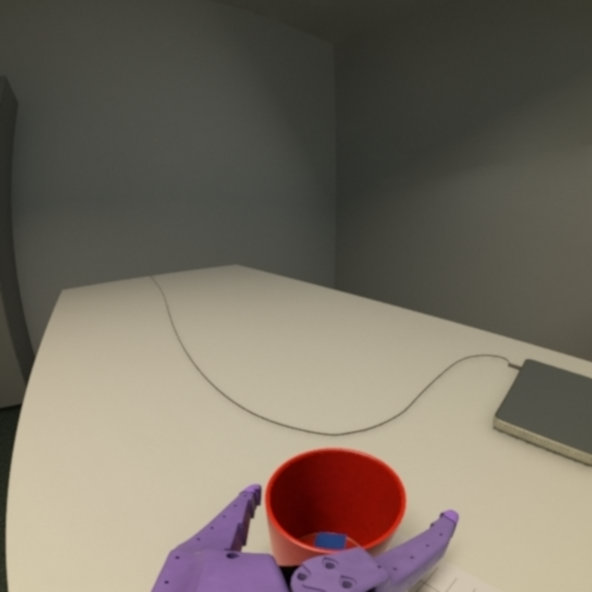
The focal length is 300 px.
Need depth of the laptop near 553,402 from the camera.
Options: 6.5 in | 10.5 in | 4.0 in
10.5 in
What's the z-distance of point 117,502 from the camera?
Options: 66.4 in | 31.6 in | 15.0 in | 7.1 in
7.1 in
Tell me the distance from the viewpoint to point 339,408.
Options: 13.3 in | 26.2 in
13.3 in
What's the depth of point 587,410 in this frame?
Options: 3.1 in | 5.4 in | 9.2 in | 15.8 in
9.2 in
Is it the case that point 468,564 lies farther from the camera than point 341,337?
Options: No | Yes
No
